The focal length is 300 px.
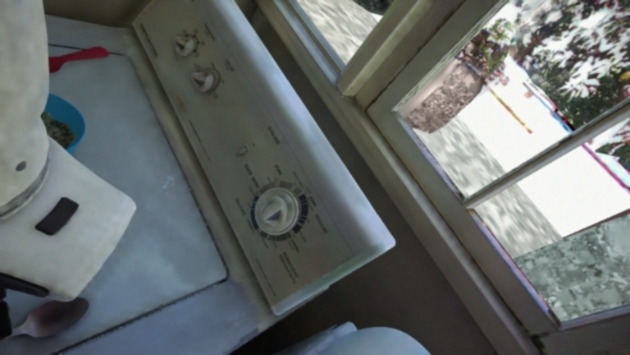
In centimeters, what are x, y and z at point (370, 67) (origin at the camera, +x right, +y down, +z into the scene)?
(11.8, -23.3, 64.6)

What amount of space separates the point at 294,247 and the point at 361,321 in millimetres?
424

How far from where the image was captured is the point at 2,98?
97mm

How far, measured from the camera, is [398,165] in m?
0.64

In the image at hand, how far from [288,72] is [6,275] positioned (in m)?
0.75

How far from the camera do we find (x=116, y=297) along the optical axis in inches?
14.87

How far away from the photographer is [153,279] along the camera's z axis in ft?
1.35

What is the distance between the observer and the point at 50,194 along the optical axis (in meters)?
0.16

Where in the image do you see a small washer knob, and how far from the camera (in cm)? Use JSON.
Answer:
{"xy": [201, 81], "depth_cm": 55.2}

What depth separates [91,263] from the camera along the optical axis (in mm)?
164

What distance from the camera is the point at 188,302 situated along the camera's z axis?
42.3 cm

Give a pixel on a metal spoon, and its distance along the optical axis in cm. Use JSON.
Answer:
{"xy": [50, 320], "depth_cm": 33.1}

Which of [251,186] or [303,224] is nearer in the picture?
[303,224]

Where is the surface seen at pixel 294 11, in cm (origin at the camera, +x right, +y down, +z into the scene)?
(-5.4, -44.4, 81.5)

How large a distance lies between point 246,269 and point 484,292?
1.377 feet

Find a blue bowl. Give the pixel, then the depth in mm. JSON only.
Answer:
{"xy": [69, 114], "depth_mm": 440}

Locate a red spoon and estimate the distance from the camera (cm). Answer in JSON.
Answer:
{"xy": [94, 51], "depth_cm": 57.5}

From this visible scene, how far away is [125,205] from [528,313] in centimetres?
63.8

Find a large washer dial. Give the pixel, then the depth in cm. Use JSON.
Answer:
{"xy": [267, 214], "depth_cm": 46.0}

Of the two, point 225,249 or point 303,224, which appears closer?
point 303,224

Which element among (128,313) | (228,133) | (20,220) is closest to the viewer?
(20,220)

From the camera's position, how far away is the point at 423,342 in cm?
65.2
